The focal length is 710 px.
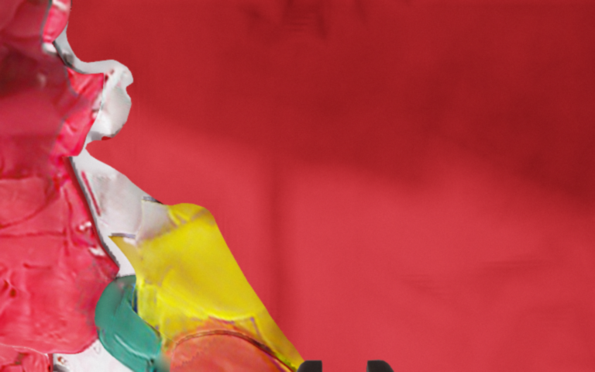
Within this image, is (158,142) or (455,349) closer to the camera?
(455,349)

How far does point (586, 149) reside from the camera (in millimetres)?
185

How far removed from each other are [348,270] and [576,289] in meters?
0.07

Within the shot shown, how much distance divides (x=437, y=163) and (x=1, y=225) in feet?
0.70

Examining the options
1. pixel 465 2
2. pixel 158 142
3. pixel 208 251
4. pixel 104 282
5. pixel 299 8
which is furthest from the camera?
pixel 104 282

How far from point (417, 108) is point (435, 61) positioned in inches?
0.60

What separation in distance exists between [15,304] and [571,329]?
0.830 feet

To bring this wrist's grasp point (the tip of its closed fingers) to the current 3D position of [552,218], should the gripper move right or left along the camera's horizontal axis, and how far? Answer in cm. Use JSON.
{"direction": "right", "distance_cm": 6.2}

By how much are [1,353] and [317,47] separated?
0.28 meters

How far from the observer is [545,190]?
196 mm

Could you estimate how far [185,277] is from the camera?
12.36 inches

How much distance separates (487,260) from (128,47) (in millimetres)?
157

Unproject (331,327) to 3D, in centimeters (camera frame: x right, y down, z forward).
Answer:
(1.2, 5.1, 25.9)

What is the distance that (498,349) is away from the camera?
22.8cm

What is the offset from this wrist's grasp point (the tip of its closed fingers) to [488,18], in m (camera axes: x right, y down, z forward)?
(0.043, -0.077, 0.072)

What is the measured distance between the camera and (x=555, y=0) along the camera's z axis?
0.18 metres

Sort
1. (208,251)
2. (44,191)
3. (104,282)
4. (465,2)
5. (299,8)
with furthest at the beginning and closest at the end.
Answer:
1. (104,282)
2. (44,191)
3. (208,251)
4. (299,8)
5. (465,2)

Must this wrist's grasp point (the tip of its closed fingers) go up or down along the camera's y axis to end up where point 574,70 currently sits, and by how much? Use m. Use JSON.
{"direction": "up", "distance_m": 0.062}

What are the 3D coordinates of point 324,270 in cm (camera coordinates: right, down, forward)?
(0.9, 2.9, 24.8)

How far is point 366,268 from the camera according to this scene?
0.785 ft

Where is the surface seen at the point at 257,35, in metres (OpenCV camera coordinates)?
(-0.013, -0.049, 0.231)

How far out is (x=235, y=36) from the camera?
23.5 centimetres

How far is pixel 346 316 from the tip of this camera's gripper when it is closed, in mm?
136

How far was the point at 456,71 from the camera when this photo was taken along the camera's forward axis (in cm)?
19.9

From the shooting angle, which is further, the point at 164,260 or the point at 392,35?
the point at 164,260

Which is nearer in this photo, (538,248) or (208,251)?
(538,248)

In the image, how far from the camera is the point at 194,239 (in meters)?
0.30
